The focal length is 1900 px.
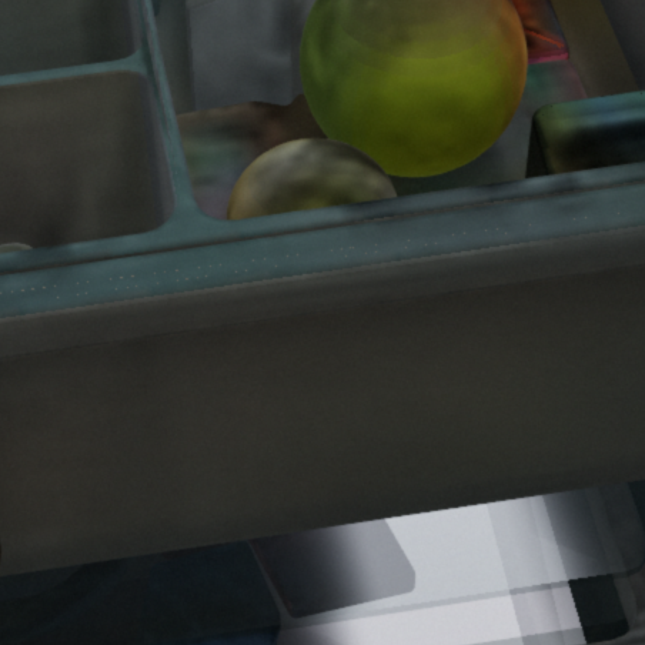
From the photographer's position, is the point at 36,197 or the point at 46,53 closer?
the point at 36,197

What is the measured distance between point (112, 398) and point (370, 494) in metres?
0.04

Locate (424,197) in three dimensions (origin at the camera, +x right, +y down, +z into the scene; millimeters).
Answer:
(12, -14, 217)

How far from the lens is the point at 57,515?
0.25 metres

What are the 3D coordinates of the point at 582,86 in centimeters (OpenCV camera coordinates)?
(4.3, -3.9, 31.4)

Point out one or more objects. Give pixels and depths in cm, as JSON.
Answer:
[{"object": "yellow ball", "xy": [376, 50], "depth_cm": 26.6}]

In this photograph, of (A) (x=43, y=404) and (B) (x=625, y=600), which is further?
(B) (x=625, y=600)

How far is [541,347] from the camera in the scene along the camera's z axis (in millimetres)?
238

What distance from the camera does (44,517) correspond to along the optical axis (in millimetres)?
248

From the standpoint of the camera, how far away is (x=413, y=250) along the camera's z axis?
213mm

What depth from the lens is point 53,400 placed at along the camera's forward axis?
0.23 m

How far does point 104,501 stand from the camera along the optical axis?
248 mm

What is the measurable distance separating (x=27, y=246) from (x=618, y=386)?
0.08 m

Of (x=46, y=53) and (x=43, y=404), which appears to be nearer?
(x=43, y=404)

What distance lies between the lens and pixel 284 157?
262 mm

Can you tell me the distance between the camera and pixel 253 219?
0.22 m

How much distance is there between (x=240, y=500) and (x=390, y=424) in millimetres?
23

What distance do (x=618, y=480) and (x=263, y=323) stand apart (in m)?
0.06
